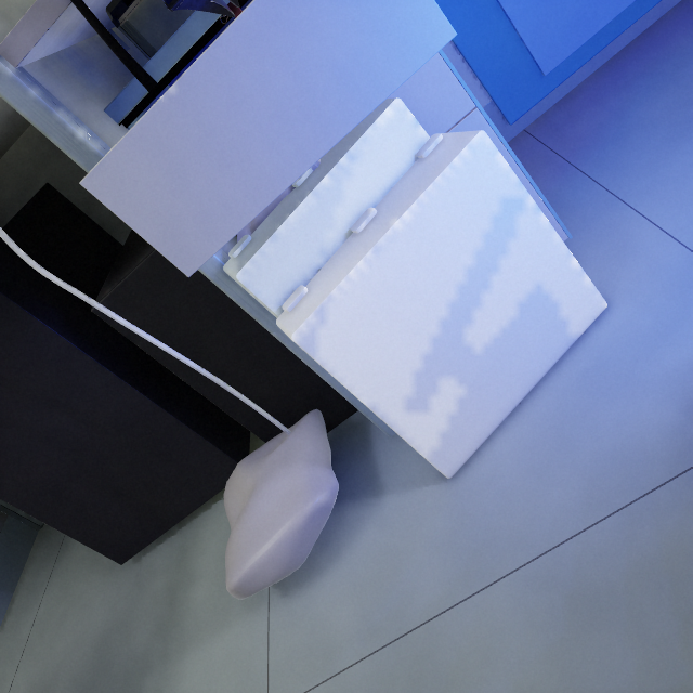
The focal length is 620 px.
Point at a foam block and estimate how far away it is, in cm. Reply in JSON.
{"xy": [458, 231], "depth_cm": 76.8}
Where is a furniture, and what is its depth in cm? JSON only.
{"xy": [324, 49], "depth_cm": 59.8}
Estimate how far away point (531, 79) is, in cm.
133.1
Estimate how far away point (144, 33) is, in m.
1.230
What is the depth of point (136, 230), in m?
0.675
